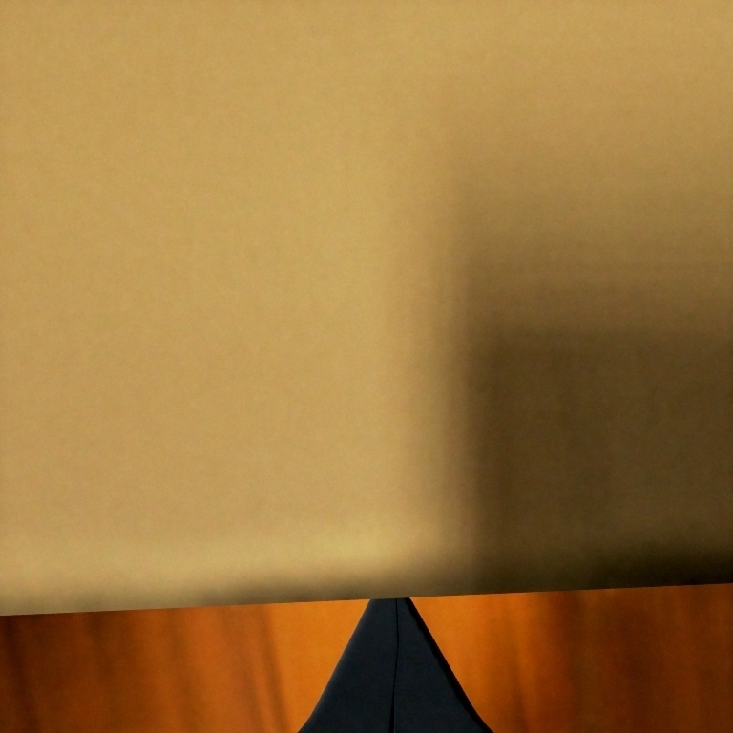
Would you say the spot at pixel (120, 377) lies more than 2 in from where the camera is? Yes
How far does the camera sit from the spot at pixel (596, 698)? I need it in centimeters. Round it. 24 cm
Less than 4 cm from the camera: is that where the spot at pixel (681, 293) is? No
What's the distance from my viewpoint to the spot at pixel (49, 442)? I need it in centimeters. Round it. 6 cm
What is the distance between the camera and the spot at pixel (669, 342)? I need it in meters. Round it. 0.07 m
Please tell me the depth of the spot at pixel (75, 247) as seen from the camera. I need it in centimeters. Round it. 6 cm
